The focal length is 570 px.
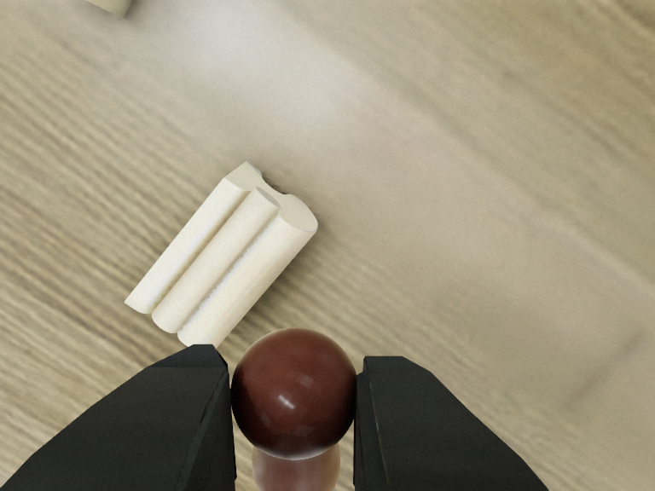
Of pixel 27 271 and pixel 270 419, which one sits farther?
pixel 27 271

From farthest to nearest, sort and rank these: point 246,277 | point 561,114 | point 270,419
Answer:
point 561,114 → point 246,277 → point 270,419

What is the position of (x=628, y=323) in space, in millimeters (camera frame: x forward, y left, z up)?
(196, -103, -27)

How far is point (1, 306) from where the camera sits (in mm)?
194

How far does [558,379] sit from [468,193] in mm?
75

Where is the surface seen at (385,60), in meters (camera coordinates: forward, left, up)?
(0.177, -0.018, 0.057)

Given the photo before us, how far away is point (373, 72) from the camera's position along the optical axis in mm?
177

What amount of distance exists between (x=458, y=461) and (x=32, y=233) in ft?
0.57

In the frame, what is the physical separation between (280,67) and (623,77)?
10.7 cm

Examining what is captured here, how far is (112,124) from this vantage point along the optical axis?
18.1cm

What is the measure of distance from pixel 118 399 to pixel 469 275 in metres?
0.14

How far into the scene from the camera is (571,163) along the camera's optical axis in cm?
18.4

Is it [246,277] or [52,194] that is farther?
[52,194]

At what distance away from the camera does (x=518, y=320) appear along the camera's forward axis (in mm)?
196

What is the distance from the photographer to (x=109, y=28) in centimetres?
17.4

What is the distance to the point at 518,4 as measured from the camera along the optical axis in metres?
0.17

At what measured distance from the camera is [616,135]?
0.597 feet
